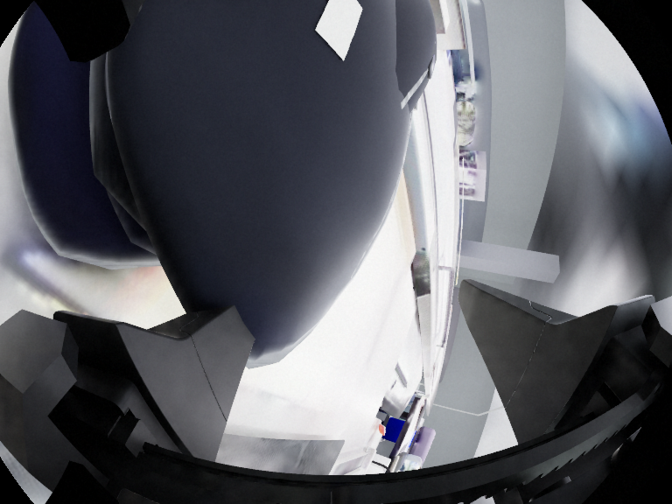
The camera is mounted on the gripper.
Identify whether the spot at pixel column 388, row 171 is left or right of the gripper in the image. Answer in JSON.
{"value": "right"}
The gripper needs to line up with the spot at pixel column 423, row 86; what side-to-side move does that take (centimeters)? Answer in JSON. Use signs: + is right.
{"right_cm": 5.3}
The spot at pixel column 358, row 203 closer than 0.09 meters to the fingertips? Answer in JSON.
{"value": true}
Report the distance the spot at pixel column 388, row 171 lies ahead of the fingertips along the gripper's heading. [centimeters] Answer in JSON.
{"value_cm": 5.5}
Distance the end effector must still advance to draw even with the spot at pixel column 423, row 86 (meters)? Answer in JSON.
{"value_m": 0.103}
